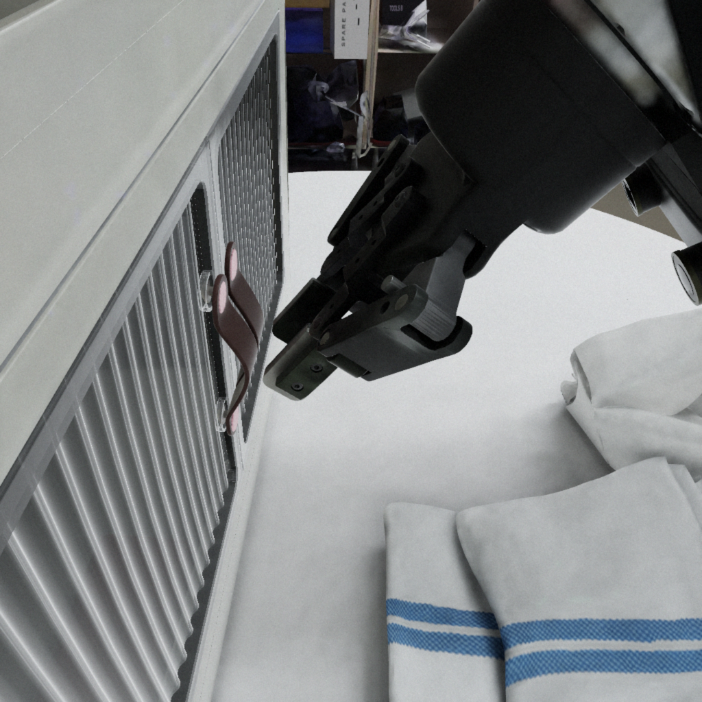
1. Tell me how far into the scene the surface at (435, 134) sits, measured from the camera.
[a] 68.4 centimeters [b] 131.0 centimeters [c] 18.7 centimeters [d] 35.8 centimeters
c
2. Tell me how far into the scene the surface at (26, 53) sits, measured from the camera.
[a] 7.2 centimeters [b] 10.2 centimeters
b
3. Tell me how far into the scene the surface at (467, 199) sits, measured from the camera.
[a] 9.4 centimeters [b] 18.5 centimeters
b
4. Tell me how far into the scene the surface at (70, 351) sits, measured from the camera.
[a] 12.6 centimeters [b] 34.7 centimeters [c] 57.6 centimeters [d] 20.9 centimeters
a
